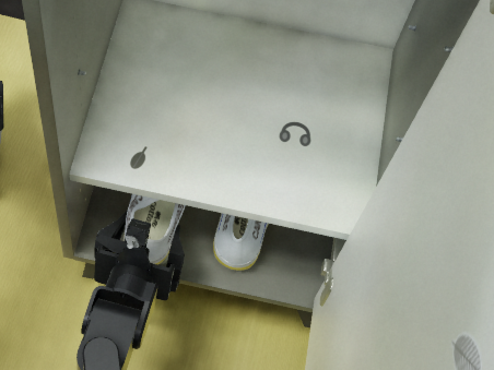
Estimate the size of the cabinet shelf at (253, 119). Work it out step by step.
True size ≈ 36.8 cm
Edge pixels: (96, 85), (381, 147)
Size in pixels = sqrt((381 - 96)^2 + (147 - 85)^2) = 292 px
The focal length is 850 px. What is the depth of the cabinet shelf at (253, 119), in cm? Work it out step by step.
Depth = focal length * true size / size in pixels = 850 * 36.8 / 292 = 107.1 cm
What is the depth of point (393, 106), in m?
1.037
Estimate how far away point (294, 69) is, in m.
1.105
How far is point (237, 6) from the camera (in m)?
1.120
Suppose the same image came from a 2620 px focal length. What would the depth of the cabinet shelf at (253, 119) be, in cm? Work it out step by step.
Depth = focal length * true size / size in pixels = 2620 * 36.8 / 292 = 330.2 cm
